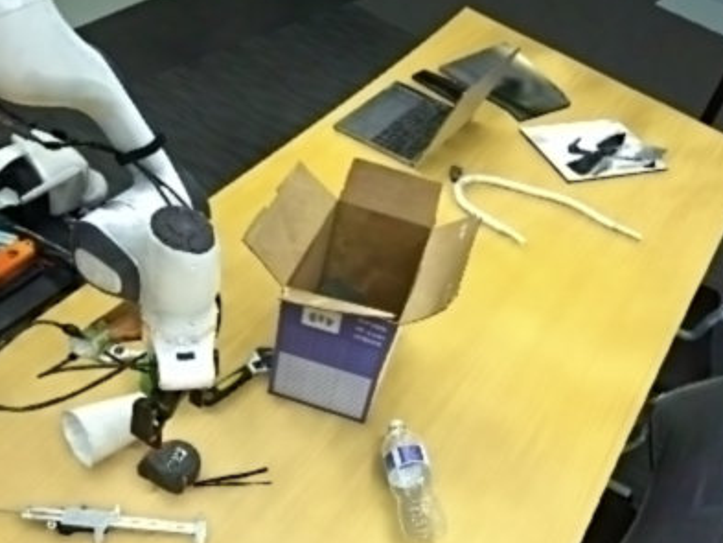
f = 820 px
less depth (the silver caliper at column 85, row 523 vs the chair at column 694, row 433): silver caliper
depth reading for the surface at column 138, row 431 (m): 1.03
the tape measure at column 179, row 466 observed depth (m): 1.14
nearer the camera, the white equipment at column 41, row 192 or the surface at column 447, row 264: surface at column 447, row 264
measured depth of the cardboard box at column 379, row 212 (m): 1.34
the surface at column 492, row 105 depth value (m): 2.20
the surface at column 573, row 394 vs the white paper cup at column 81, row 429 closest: white paper cup at column 81, row 429
